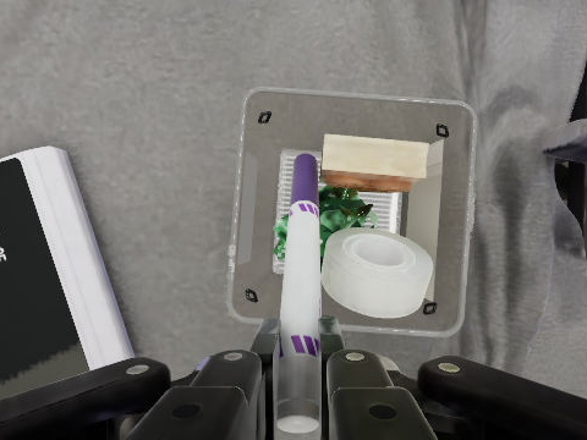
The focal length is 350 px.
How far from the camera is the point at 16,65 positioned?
23.5 centimetres

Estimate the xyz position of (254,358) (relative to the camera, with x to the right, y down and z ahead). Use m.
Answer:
(-0.008, 0.030, 0.076)

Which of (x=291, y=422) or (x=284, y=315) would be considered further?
(x=284, y=315)

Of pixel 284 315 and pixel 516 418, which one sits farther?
pixel 284 315

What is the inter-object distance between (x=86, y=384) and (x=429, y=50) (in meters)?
0.244

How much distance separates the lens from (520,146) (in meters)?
0.213

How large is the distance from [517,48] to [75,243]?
294 millimetres

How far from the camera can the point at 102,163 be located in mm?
232

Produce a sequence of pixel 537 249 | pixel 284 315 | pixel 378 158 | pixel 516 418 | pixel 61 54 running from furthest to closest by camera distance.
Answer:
pixel 61 54 > pixel 537 249 > pixel 378 158 > pixel 284 315 > pixel 516 418

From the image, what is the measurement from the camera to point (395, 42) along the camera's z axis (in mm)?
223

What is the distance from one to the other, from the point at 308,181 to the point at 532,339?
164 millimetres

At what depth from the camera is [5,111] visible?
0.235 metres

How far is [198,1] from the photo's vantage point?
229mm

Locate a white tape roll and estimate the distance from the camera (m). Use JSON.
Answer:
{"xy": [396, 279], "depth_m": 0.150}

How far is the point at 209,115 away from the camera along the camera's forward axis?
229 mm

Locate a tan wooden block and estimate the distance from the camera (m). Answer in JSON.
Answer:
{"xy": [373, 175], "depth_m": 0.172}

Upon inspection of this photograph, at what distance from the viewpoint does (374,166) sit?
0.169 meters

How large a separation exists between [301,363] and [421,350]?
148 millimetres

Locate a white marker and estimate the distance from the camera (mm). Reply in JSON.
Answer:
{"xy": [303, 413], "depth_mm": 90}

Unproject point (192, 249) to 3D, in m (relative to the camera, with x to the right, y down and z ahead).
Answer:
(-0.064, 0.019, 0.228)
